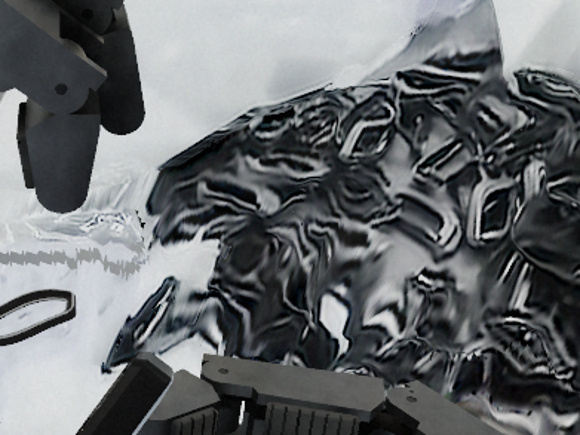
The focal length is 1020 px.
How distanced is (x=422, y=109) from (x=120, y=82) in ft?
1.90

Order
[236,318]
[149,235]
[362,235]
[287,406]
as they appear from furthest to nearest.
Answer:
[362,235]
[149,235]
[236,318]
[287,406]

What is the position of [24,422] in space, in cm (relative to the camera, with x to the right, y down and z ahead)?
(-15.1, 11.7, 57.0)

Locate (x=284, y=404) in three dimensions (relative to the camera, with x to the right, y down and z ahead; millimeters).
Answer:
(-2, 50, 273)

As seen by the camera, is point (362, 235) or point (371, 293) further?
point (362, 235)

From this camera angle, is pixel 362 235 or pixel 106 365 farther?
pixel 362 235

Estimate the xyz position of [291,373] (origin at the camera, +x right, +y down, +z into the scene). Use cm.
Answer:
(0.0, 4.4, 28.6)

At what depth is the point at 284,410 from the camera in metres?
0.27

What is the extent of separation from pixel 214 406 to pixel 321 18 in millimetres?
656

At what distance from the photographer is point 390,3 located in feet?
3.01

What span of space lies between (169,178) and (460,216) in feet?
0.68

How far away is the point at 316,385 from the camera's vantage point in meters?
0.28

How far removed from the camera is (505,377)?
59.6 cm

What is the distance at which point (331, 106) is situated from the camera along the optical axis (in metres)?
0.83

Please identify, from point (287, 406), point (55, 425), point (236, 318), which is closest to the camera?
point (287, 406)

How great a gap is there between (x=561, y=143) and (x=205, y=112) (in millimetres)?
261

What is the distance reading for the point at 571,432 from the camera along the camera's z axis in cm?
55.6

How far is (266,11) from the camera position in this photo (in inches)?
34.43

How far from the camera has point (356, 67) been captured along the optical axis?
0.84 m

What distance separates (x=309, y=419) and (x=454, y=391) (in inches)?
12.79

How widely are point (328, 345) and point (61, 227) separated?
0.20 metres

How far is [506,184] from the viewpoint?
741 millimetres

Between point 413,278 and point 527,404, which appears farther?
point 413,278
